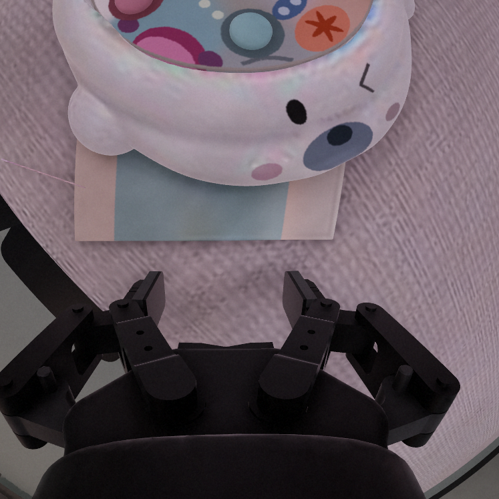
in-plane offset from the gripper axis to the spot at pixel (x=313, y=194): right: 53 mm, up: 50 mm
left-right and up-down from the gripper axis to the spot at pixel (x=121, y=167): left: 60 mm, up: 66 mm
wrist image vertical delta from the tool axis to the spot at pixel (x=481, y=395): down: 187 mm
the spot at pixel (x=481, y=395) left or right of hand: right
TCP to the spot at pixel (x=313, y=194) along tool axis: 20 mm
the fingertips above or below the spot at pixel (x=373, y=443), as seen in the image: above
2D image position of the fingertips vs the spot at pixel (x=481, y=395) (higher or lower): higher
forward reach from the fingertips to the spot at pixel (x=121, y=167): 21 mm
